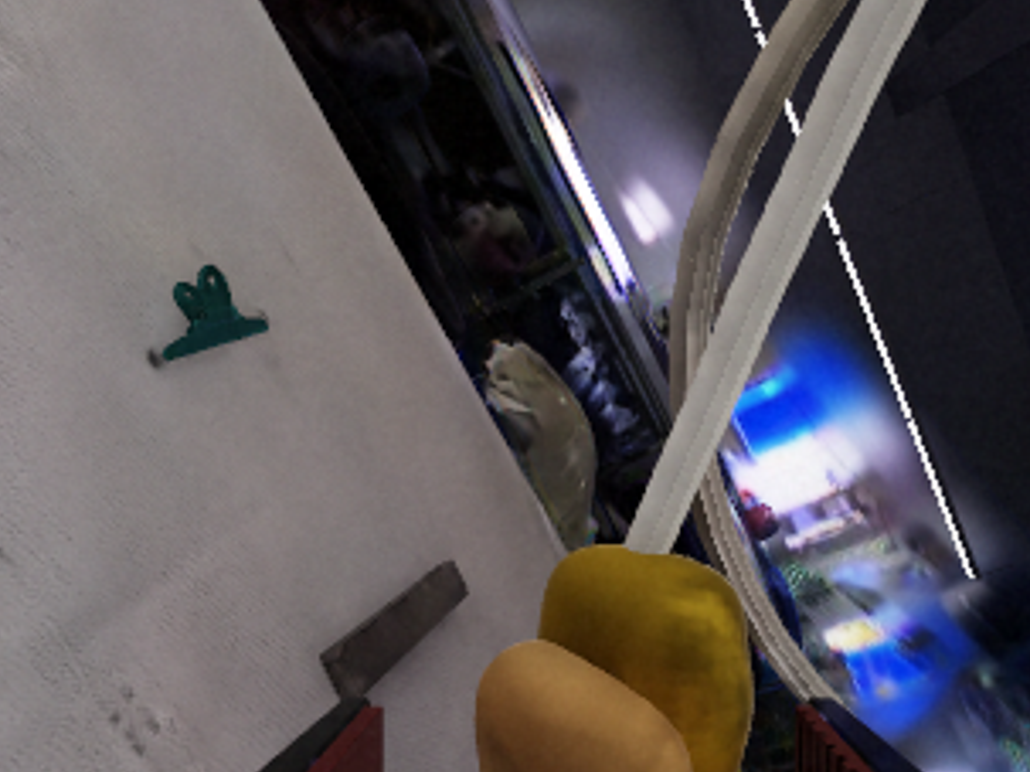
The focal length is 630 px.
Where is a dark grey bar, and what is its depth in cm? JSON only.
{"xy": [389, 637], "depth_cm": 59.2}
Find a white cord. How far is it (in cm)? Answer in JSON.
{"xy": [749, 304], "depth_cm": 10.5}
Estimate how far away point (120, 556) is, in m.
0.42
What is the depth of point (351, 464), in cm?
68.2
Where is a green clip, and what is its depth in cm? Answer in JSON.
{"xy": [205, 324], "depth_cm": 54.9}
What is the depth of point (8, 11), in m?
0.51
